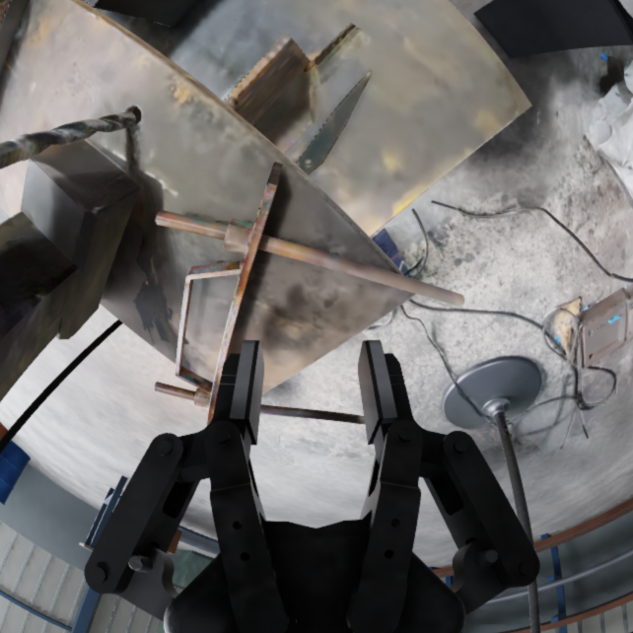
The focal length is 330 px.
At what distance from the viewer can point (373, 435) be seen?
11.3cm

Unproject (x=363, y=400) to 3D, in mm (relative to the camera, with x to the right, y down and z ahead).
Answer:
(19, 34, 130)

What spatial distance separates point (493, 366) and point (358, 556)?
1164 millimetres

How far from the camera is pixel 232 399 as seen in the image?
0.111 m

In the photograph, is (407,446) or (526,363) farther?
(526,363)

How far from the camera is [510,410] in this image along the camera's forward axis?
1.144 m

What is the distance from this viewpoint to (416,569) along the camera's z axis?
68mm

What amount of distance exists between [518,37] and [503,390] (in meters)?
1.122

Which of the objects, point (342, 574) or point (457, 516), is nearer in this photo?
point (342, 574)

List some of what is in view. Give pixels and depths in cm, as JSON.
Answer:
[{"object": "grey metal wedge", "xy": [313, 159], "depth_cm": 34.5}, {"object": "dark round base stand", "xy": [520, 388], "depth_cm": 107.5}, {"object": "rusty metal bracket", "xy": [235, 237], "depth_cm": 19.9}, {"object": "black power cables", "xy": [572, 341], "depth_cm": 91.7}]

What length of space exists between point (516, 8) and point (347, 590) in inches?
30.46

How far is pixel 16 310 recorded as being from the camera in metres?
0.141

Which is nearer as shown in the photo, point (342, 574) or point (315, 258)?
point (342, 574)

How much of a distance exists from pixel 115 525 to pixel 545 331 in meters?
1.231

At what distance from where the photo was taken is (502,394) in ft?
3.553

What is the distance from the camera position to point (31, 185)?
6.17 inches

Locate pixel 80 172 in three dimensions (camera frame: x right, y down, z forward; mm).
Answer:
(-167, -102, 173)

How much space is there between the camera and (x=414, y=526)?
7.3 centimetres
